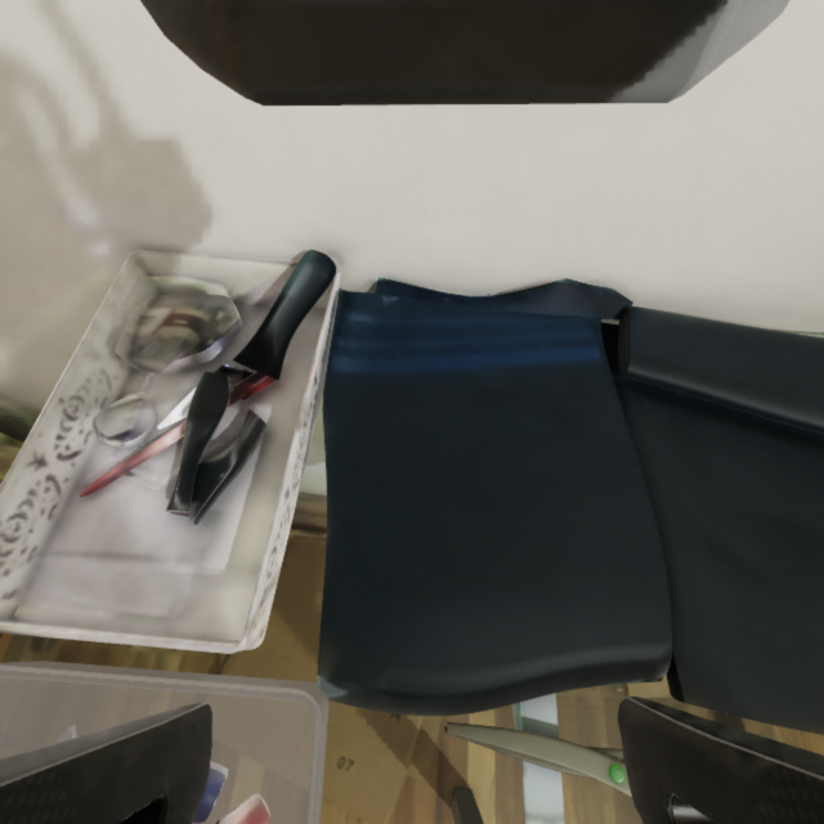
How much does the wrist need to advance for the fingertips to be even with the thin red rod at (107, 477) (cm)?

20 centimetres

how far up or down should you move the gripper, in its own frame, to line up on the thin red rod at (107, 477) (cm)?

up 3 centimetres

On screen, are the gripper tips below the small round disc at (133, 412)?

yes

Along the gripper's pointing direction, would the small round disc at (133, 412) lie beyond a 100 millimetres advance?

yes

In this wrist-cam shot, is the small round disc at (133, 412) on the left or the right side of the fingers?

left

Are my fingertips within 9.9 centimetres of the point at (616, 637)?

no

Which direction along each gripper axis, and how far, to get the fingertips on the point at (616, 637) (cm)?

right 11 centimetres, down 6 centimetres and forward 16 centimetres

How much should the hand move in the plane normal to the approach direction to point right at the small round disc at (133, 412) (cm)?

left 20 centimetres and up 7 centimetres

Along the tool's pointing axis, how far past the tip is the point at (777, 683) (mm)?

158 millimetres

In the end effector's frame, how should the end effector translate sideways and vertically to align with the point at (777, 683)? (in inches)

right 8 inches and down 3 inches

